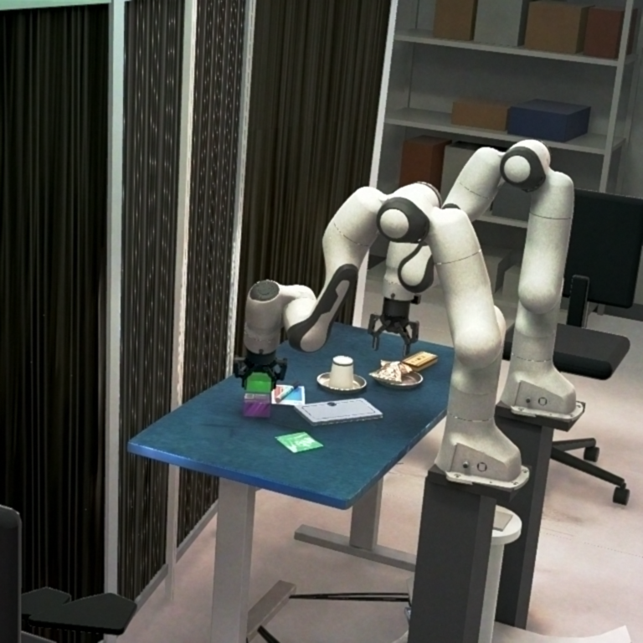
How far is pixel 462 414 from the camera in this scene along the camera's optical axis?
3.003 meters

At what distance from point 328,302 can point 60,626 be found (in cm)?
93.8

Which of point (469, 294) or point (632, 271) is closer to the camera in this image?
point (469, 294)

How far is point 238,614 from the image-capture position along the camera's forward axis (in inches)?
126.95

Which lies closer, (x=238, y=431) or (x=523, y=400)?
(x=238, y=431)

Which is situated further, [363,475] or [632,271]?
[632,271]

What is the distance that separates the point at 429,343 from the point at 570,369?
0.793 m

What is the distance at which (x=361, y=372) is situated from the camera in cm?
371.5

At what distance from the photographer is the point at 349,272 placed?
300.5 cm

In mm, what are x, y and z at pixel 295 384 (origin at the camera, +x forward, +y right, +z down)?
(3531, -72, 172)

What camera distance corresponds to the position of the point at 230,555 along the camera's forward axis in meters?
3.187

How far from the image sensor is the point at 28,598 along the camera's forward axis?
9.190ft

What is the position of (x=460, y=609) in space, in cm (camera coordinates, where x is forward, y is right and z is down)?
(312.0, 33.3, 69.1)

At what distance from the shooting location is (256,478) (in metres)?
3.005

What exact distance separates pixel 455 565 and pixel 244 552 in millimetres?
515

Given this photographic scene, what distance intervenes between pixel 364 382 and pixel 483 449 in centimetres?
65.5

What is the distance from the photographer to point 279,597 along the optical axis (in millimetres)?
3832
